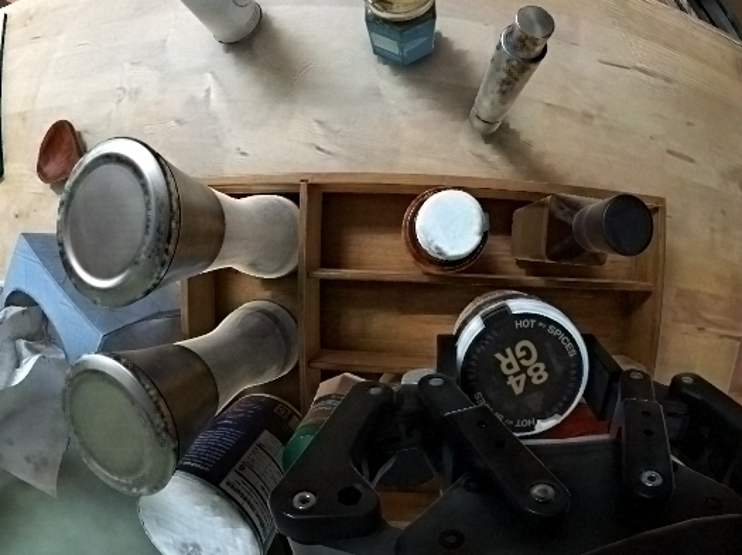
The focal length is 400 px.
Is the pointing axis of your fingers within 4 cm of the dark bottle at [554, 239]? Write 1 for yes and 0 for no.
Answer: 0
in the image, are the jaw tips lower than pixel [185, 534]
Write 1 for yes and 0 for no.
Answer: 0
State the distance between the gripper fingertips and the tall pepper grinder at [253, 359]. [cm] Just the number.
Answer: 16.0
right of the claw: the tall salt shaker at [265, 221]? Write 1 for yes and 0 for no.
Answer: 0
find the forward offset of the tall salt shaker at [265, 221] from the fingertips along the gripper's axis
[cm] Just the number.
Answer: 7.6
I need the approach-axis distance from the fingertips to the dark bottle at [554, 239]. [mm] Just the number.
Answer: 52
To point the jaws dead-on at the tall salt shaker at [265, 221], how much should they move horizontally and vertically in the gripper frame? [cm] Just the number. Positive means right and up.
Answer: [-14.0, 4.7]
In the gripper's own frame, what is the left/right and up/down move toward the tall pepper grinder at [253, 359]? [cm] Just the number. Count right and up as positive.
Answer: [-14.8, -3.6]
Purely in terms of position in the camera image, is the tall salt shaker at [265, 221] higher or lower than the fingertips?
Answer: higher
